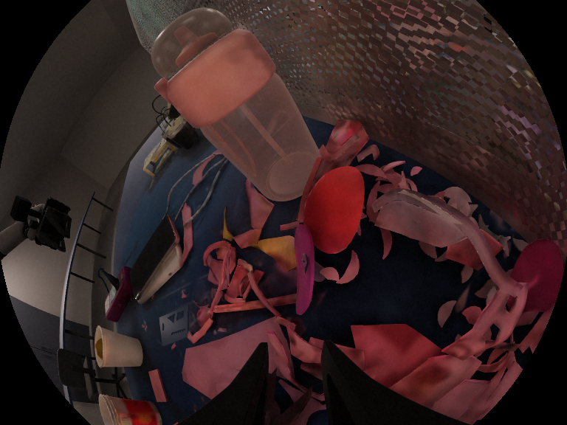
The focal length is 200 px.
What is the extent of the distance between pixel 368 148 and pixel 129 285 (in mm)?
433

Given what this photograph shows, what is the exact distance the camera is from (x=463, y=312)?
0.278 ft

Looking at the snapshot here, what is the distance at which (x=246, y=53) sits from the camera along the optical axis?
0.317 ft

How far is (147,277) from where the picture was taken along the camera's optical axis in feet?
0.84

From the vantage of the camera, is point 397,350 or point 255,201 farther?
point 255,201

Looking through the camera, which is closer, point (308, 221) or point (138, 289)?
point (308, 221)

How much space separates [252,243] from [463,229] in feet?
0.61

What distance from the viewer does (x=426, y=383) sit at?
6.7 cm

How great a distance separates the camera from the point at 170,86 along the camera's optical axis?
3.96 inches

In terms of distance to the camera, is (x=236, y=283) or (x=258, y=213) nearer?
(x=236, y=283)

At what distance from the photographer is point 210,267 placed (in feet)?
0.72

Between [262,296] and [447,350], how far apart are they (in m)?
0.14

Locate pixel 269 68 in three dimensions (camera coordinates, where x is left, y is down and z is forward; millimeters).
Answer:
(10, -102, 114)

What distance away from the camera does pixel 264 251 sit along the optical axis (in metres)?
0.20

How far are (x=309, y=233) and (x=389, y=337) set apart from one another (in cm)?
9.7

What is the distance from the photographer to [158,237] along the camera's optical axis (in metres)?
0.28

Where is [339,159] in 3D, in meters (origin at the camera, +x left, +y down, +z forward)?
(-0.052, -0.050, 0.173)

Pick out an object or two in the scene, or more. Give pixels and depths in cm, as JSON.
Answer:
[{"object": "black smartphone", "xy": [140, 280], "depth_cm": 26.2}, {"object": "magenta disc", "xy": [306, 279], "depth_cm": 12.7}, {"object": "paper cup", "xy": [129, 351], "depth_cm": 19.3}]
